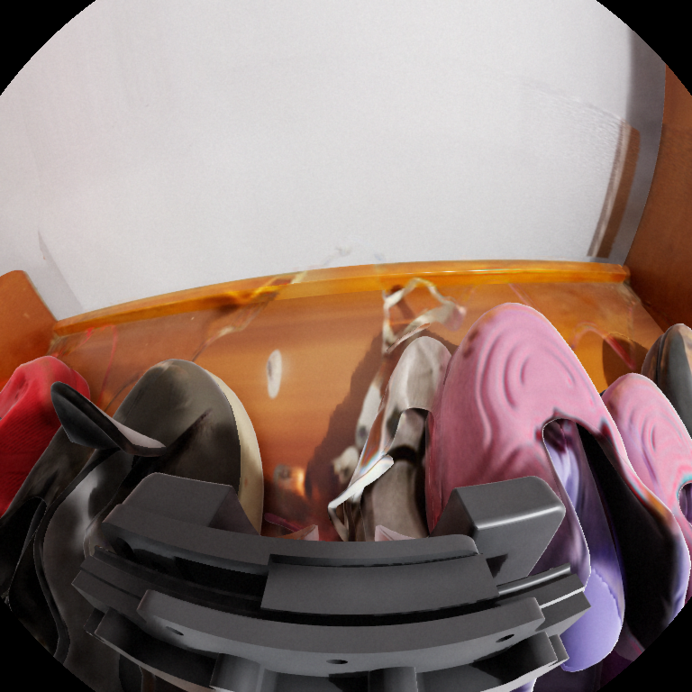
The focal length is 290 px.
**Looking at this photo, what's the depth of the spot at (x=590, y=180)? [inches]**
11.1 in.

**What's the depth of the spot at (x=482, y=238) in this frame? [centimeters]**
37.0 cm.

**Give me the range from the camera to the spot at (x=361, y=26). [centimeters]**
17.5 cm.

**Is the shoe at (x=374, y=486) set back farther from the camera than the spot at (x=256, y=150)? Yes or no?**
No.

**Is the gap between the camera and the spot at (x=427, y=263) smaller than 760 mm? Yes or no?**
Yes.

